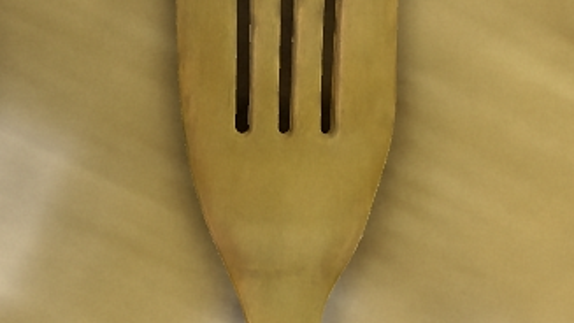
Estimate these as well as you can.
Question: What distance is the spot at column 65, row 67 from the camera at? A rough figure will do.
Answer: In this image, the depth of the spot at column 65, row 67 is roughly 14 centimetres.

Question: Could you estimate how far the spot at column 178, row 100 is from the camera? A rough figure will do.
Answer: Measured from the camera, the spot at column 178, row 100 is 15 centimetres away.

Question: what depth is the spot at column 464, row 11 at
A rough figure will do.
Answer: Along the camera's viewing axis, the spot at column 464, row 11 is 15 centimetres out.

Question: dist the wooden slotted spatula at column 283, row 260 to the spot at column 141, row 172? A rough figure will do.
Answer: The segment joining the wooden slotted spatula at column 283, row 260 and the spot at column 141, row 172 has a length of 5 centimetres.

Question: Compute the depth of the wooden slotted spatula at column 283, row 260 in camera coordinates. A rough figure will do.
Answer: The wooden slotted spatula at column 283, row 260 lies at roughly 14 centimetres from the camera.

